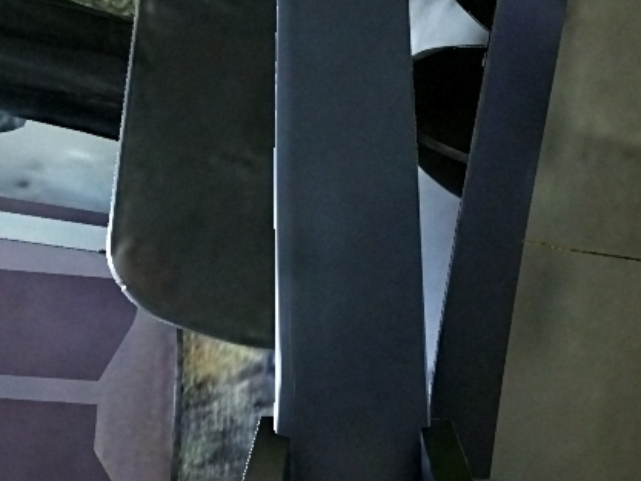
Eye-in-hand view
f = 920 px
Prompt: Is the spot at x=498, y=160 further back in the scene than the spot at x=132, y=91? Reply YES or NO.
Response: NO

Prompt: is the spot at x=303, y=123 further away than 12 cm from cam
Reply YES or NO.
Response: YES

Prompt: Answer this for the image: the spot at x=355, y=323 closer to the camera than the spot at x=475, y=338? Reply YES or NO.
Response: YES

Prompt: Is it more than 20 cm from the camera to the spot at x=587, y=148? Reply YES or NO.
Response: YES

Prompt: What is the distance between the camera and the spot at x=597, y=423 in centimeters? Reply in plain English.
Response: The depth is 24.2 cm.

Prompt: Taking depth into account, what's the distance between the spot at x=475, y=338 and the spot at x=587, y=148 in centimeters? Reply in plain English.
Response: My estimate is 5.8 cm.

